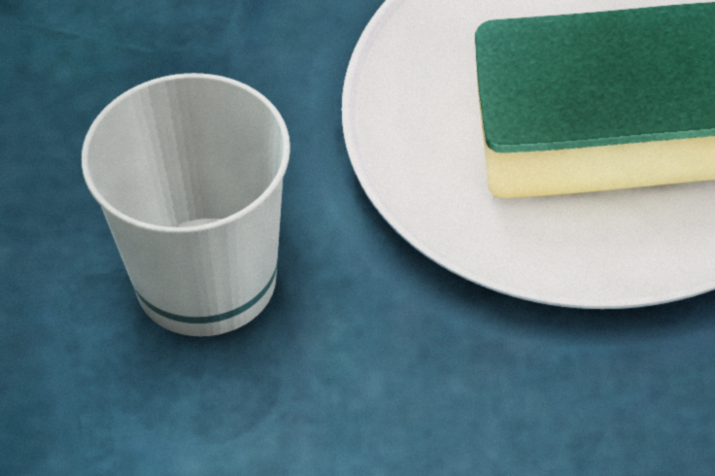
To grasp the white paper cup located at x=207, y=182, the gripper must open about 69 millimetres.
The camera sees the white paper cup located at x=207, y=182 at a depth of 1153 millimetres.
